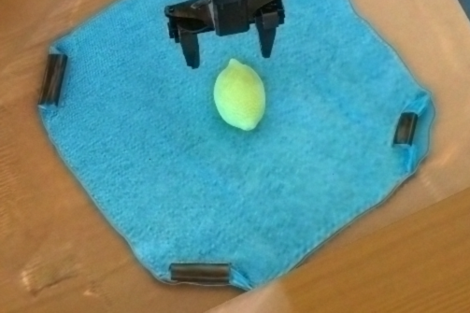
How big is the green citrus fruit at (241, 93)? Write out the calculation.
True span: about 5.1 cm
Endpoints: (226, 122), (254, 70)
Span in pixels = sqrt((254 - 226)^2 + (122 - 70)^2) = 59 px
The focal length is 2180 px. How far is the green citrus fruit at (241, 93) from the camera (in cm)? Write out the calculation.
Distance from the camera = focal length * true span / span in pixels = 2180 * 5.1 / 59 = 188.4 cm
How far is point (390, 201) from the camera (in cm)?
186.3
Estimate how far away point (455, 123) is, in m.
1.895
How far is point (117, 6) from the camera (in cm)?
192.9
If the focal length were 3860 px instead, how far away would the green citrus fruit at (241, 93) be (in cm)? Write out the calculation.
Distance from the camera = focal length * true span / span in pixels = 3860 * 5.1 / 59 = 333.7 cm
